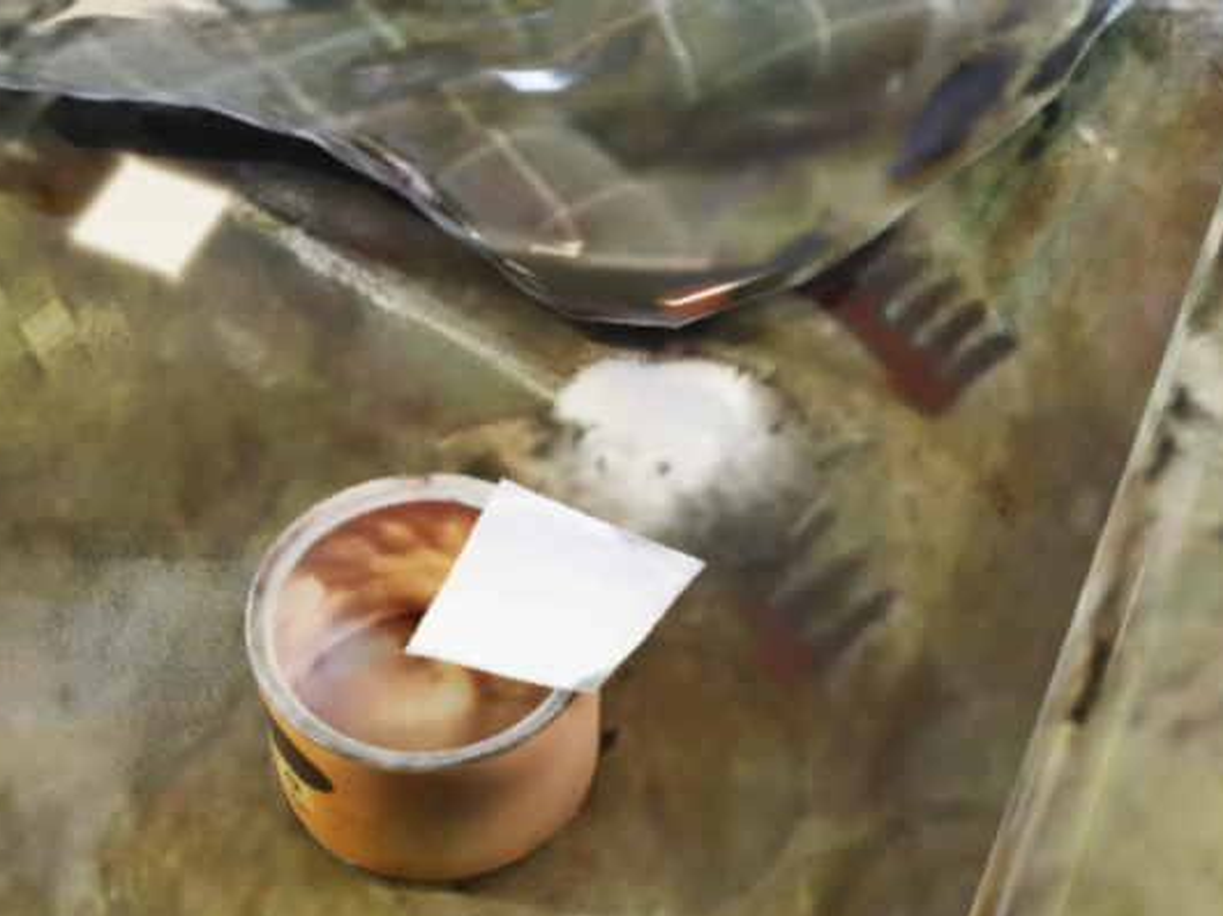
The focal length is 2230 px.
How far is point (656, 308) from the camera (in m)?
0.65
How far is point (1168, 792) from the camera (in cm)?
40.7
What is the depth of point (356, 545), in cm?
56.7
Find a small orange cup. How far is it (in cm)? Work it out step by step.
Position in the image: (430, 762)
Endpoints: (255, 576), (599, 752)
Span in pixels = sqrt((599 - 255)^2 + (752 - 576)^2) = 386 px
Physical span ≈ 9.4 cm
Depth = focal length * physical span / span in pixels = 2230 * 9.4 / 386 = 54.3 cm
